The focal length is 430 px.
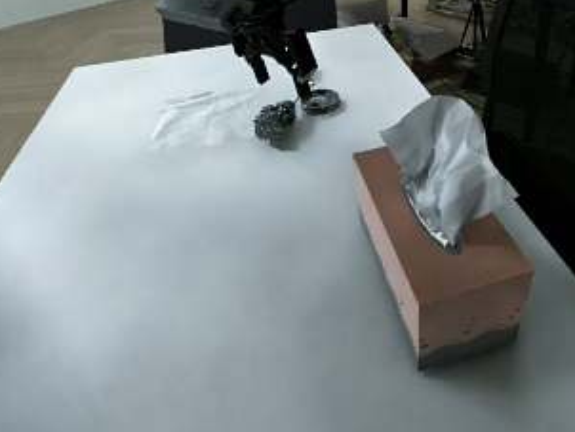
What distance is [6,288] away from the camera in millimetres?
670

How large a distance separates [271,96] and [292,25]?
1.484ft

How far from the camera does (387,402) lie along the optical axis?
17.23 inches

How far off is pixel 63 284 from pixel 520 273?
0.568 metres

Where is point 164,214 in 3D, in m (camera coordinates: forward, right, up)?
(0.717, -0.171, 0.012)

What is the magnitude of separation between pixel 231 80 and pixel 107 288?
1.887ft

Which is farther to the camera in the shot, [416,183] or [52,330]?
[52,330]

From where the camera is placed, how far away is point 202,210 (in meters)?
0.706

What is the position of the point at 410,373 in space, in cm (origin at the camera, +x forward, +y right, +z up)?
(45.0, 13.4, -16.0)

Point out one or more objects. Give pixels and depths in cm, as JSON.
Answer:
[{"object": "orange tissue box", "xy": [463, 318], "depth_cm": 39.5}, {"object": "white tissue sheet", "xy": [212, 132], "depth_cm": 86.7}]

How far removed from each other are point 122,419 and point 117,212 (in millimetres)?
335

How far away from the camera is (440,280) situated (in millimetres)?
377

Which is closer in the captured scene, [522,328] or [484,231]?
[484,231]

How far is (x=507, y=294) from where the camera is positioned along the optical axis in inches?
14.97

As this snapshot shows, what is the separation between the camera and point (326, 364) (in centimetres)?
48.2

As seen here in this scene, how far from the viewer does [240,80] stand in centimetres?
101.6

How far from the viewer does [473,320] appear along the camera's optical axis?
0.401m

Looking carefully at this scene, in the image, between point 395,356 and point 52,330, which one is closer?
point 395,356
